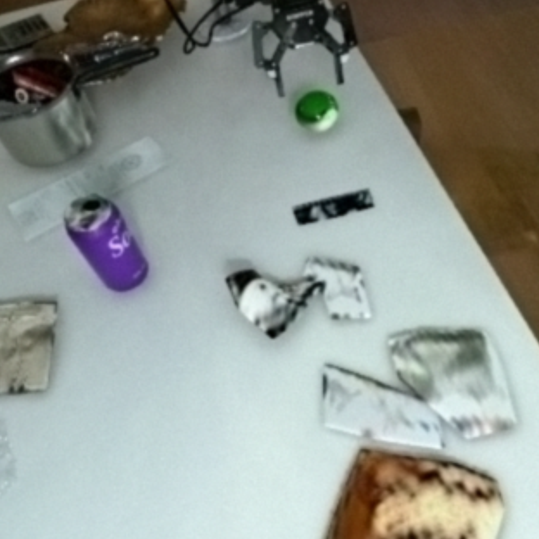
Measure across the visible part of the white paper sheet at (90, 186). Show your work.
Real size ≈ 24.6 cm
Opposite edges: (17, 223), (163, 150)
Size in the image = √((163 - 17)² + (223 - 150)²) = 163 px
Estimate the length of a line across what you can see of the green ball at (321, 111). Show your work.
Real size ≈ 6.4 cm
Opposite edges: (295, 111), (338, 111)
Size in the image = 338 - 295 = 43 px
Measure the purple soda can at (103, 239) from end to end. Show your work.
Real size ≈ 12.7 cm
Opposite edges: (79, 196), (131, 289)
Size in the image = √((131 - 79)² + (289 - 196)²) = 107 px
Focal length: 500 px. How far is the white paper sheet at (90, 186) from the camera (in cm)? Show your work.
Depth = focal length × real size / size in the image = 500 × 24.6 / 163 = 75.5 cm
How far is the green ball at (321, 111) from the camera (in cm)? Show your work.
Depth = focal length × real size / size in the image = 500 × 6.4 / 43 = 74.4 cm
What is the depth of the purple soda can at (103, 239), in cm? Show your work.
Depth = focal length × real size / size in the image = 500 × 12.7 / 107 = 59.3 cm
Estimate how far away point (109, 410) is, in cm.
58.1
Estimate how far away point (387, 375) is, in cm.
56.5
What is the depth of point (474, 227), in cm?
157.5
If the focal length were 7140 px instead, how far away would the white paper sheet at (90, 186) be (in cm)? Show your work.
Depth = focal length × real size / size in the image = 7140 × 24.6 / 163 = 1077.6 cm
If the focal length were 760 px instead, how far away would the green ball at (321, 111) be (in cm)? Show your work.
Depth = focal length × real size / size in the image = 760 × 6.4 / 43 = 113.1 cm
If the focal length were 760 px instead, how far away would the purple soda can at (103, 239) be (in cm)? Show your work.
Depth = focal length × real size / size in the image = 760 × 12.7 / 107 = 90.2 cm
